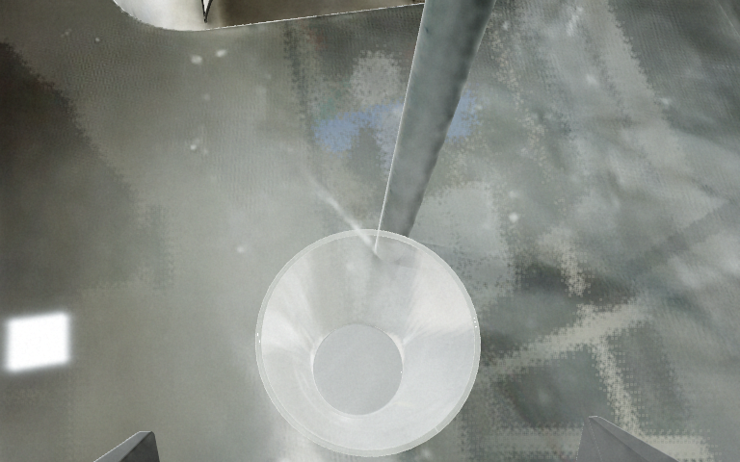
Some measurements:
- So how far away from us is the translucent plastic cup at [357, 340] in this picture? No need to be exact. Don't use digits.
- twenty-five centimetres
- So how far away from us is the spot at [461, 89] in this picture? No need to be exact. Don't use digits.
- fourteen centimetres
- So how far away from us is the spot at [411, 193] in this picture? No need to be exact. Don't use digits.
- nineteen centimetres
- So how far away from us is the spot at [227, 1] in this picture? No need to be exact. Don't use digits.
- forty-eight centimetres
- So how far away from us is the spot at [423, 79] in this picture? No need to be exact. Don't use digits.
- thirteen centimetres
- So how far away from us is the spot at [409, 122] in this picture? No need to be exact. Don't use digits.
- fifteen centimetres
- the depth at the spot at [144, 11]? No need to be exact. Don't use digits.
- forty-two centimetres
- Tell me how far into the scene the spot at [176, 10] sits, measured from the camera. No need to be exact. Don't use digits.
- forty-six centimetres
